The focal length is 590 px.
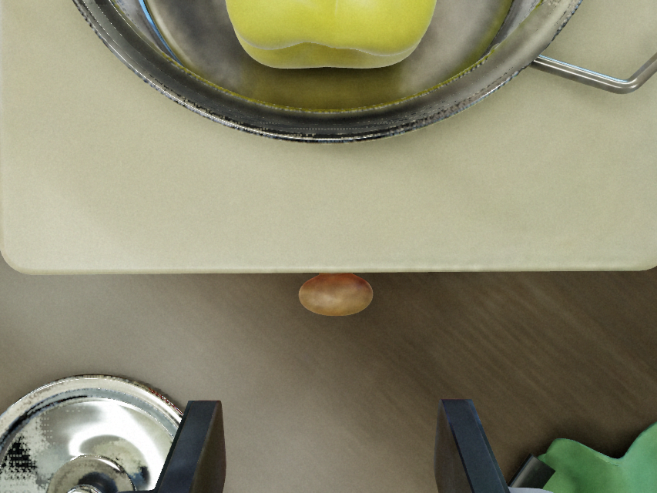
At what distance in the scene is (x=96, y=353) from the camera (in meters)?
0.239

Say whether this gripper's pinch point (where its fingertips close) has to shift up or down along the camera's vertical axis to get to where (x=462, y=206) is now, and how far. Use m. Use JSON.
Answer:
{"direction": "up", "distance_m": 0.053}

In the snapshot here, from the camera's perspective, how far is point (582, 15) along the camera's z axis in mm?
128

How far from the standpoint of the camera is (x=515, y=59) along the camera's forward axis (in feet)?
0.319

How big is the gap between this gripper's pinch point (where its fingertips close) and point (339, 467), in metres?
0.106

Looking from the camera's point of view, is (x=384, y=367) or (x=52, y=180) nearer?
(x=52, y=180)

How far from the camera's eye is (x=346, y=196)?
129 mm

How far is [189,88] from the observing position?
3.86 inches

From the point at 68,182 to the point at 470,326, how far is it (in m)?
0.166

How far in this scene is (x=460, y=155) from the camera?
12.9 cm

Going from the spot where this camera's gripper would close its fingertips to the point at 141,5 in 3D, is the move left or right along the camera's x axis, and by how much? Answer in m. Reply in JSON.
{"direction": "left", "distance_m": 0.041}

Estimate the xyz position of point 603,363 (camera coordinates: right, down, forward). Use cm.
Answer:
(11.2, 4.7, 23.9)

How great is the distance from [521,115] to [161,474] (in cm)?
10.5

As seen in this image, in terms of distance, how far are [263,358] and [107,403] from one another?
0.065 m

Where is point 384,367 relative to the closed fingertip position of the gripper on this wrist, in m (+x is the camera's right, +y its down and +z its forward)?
(0.022, 0.005, 0.097)

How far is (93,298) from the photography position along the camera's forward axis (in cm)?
23.9

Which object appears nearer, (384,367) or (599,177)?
(599,177)

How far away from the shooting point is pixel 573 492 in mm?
236

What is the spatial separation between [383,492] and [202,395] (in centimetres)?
8.3

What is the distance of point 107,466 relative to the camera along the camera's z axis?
23.4 cm

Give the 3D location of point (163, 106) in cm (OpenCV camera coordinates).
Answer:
(-3.6, -3.1, 12.9)

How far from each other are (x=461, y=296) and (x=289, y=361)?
7.5 centimetres

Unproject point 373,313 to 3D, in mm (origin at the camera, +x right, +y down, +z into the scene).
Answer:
(19, 27, 239)

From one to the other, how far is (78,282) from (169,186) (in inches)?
5.18
